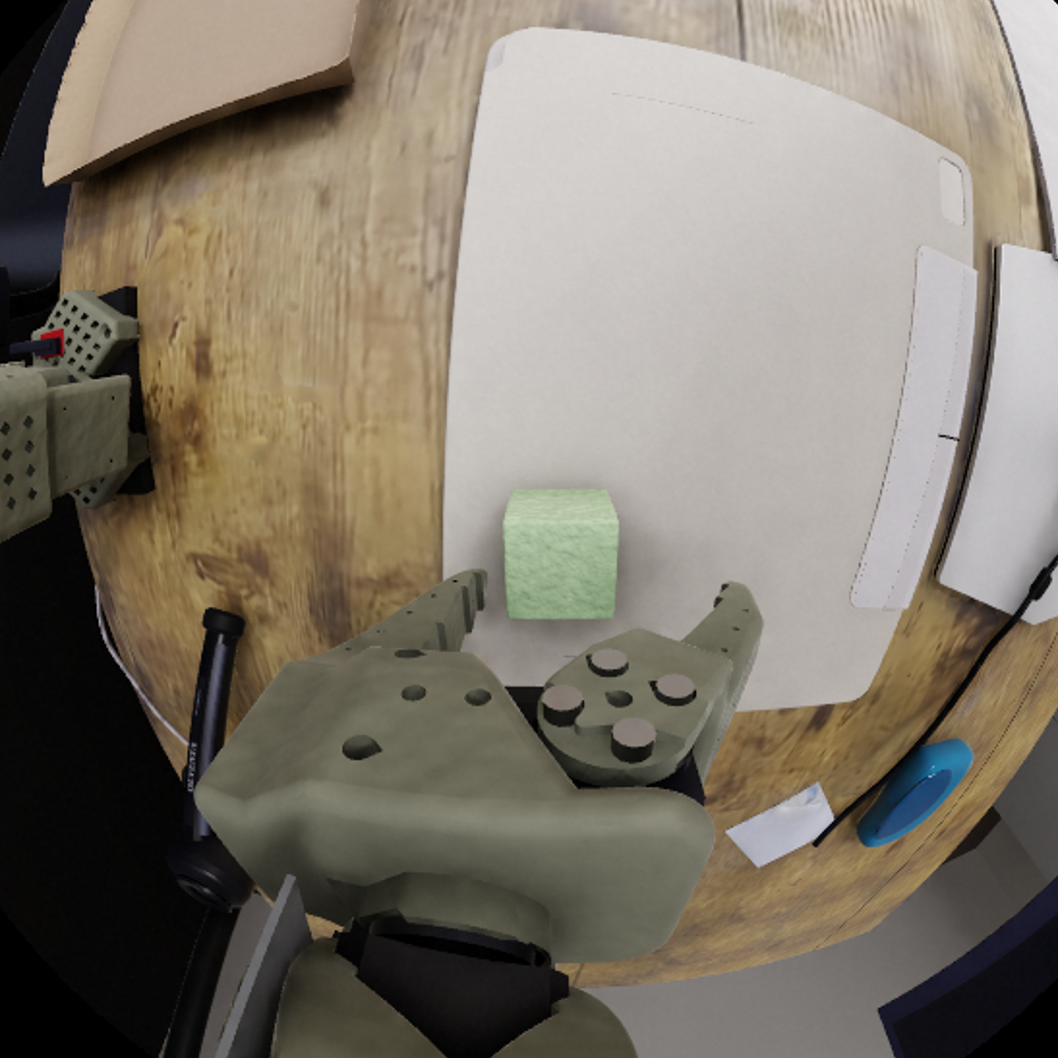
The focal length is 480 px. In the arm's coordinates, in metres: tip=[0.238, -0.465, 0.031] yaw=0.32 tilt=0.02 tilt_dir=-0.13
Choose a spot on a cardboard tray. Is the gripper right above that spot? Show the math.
Cardboard tray: at (235, 57)
Spot straight below the gripper: (542, 571)
Offset right in the image ≈ -0.143 m
Offset up in the image ≈ 0.219 m
Image right, in the arm's axes = (cos(yaw), sin(yaw)) = (cos(0.32), sin(0.32)) = (0.949, 0.315)
Image up, in the arm's axes = (-sin(yaw), cos(yaw)) = (-0.315, 0.949)
Move = offset right × image right + offset up × image up = -0.143 × (0.949, 0.315) + 0.219 × (-0.315, 0.949) = (-0.205, 0.163) m
Goal = tip + move = (0.238, -0.465) + (-0.205, 0.163) = (0.033, -0.302) m
Distance to move = √((-0.205)² + 0.163²) = 0.262 m
Lined up (within 0.02 m)? 0.262 ≥ 0.02, so no
